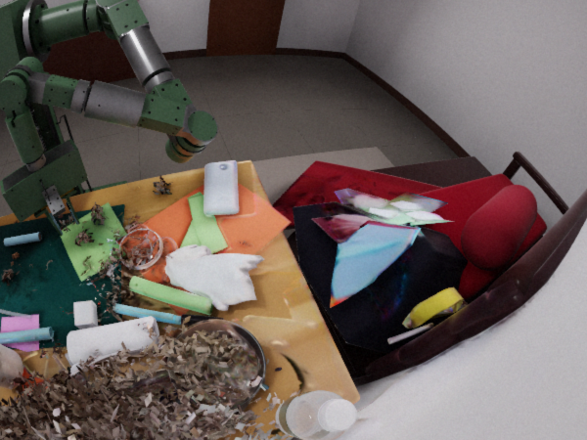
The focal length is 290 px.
How much farther the orange paper sheet at pixel [250, 227] is than the light blue cylinder at pixel [158, 316] from the camera: 16.4cm.
The z-distance from the camera to the light green paper tube at pixel [155, 292] is 42.2cm.
A string stretched from the orange paper sheet at pixel [250, 227] to the light blue cylinder at pixel [158, 316] would measure 25.2cm.
Of the pair point [95, 423] and point [321, 209], the one farther out is point [321, 209].
Depth-wise, of point [584, 216] and point [16, 239], the nearer is point [16, 239].
The actual distance between point [16, 239] and the light green paper tube at pixel [155, 292] is close to 36.9cm.
Seen from the camera, point [390, 305] lies at a depth of 67.5cm.
Between point [546, 391] and point [419, 272], the object deeper in the scene is point [419, 272].
